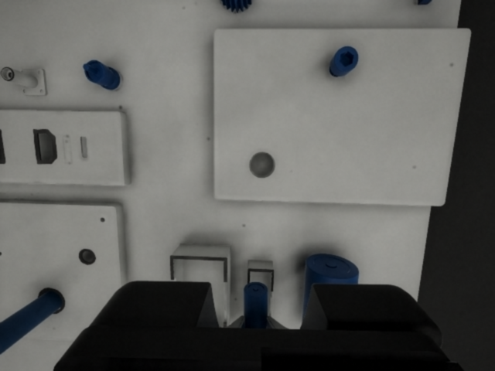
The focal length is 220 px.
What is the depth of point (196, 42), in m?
0.15
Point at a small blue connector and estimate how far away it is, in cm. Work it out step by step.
Location: (96, 73)
Opposite edges: (96, 84), (105, 65)
Size in pixels = √((105 - 96)² + (84 - 65)²) = 21 px
True size ≈ 1.3 cm
Depth = focal length · true size / size in pixels = 220 · 1.3 / 21 = 13.6 cm
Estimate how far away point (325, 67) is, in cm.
13.3
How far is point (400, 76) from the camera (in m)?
0.13
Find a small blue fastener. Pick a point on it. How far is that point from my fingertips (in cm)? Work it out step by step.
Where the fingertips would meet: at (254, 321), depth ≈ 14.1 cm
Small blue fastener: at (341, 66), depth ≈ 11.9 cm
Forward = object depth - fingertip depth = 11.9 - 14.1 = -2.2 cm
Right of the fingertips ≈ 4.6 cm
Down from the fingertips ≈ -15.3 cm
Distance = √(forward² + right² + down²) = √((-2.2)² + 4.6² + (-15.3)²) = 16.1 cm
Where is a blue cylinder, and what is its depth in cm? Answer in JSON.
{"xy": [52, 300], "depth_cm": 16.4}
